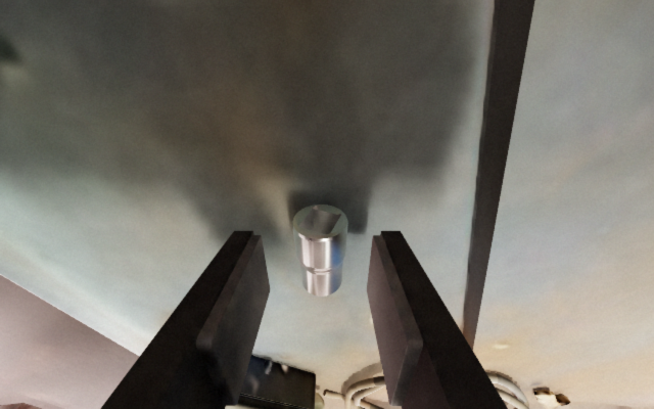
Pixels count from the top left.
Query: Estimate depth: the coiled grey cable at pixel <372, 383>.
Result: Looks like 17.9 cm.
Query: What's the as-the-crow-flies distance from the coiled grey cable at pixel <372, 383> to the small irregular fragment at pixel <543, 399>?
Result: Somewhere around 14.2 cm.
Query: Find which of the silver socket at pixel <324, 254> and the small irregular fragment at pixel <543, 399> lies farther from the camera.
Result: That's the small irregular fragment.
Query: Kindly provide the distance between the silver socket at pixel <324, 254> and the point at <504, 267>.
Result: roughly 8.5 cm
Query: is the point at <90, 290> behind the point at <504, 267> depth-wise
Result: yep
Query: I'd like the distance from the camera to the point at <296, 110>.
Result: It's roughly 7.4 cm from the lens.
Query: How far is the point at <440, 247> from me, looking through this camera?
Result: Approximately 11.0 cm.
